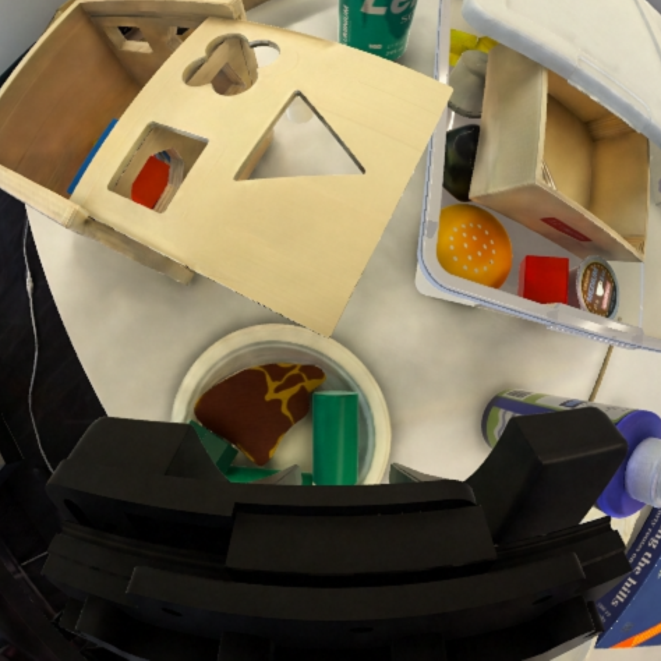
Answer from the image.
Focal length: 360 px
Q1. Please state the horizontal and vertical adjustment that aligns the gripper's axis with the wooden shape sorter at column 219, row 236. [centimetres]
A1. left 4.7 / up 10.2

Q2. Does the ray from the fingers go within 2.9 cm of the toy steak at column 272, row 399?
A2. no

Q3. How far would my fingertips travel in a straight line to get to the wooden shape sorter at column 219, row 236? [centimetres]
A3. 11.3

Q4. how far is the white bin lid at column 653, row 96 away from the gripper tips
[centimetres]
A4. 31.2

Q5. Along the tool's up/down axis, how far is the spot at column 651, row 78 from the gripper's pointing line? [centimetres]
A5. up 22.7

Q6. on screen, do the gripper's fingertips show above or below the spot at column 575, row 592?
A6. above

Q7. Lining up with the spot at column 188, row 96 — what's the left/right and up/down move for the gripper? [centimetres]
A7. left 6.9 / up 16.0

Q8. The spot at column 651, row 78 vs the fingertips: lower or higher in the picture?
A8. higher

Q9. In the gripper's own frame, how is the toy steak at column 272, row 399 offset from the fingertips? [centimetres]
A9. left 4.6 / down 2.1 / forward 7.7

